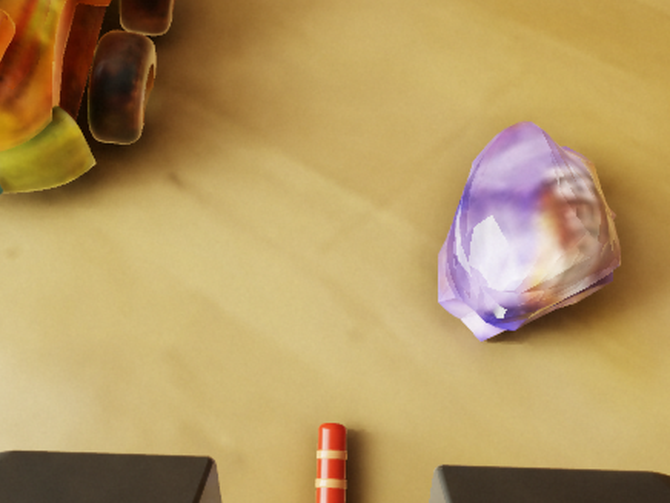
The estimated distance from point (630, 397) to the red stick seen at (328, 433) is 8 centimetres.
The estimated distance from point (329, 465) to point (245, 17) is 15 centimetres.
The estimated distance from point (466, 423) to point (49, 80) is 14 centimetres.
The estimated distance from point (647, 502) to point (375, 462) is 12 centimetres.
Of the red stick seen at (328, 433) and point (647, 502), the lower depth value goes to point (647, 502).
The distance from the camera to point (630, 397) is 17 centimetres.
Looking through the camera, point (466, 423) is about 17 centimetres away.
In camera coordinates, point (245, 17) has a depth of 22 centimetres.
